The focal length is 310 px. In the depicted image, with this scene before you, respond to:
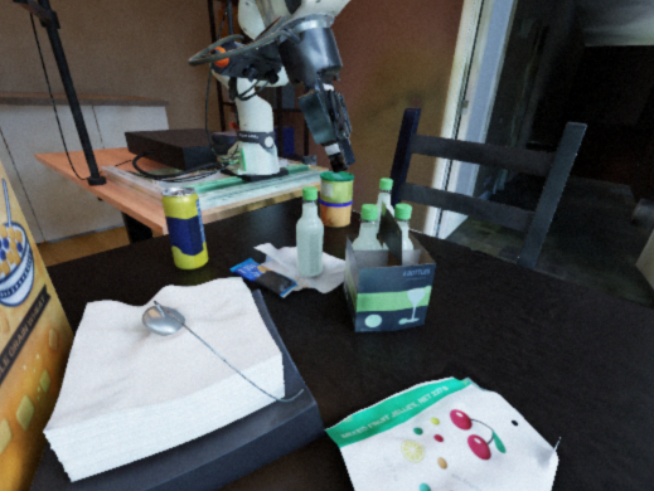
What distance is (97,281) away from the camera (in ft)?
1.871

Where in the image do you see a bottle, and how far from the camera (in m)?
[308,254], 0.561 m

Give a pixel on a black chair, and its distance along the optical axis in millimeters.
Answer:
(445,146), 759 millimeters

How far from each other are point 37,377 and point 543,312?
66.8cm

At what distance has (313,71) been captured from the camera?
381mm

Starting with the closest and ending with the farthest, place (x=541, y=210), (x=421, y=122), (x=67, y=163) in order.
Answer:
(x=541, y=210) < (x=67, y=163) < (x=421, y=122)

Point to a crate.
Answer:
(373, 299)

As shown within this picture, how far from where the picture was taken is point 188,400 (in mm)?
267

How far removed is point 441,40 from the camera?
186.4 centimetres

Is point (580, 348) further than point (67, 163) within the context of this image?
No

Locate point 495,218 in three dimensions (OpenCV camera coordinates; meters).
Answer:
(0.406, -0.065, 0.705)

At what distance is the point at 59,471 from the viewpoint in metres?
0.266

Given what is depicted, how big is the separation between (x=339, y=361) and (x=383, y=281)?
0.120 m

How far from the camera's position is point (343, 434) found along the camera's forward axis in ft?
0.982

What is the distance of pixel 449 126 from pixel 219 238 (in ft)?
5.983

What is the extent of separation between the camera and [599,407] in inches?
13.49

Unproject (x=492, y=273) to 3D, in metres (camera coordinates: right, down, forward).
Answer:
(0.343, 0.058, 0.612)

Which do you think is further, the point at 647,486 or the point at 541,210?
the point at 541,210

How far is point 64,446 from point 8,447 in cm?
7.2

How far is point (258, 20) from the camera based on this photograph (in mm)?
852
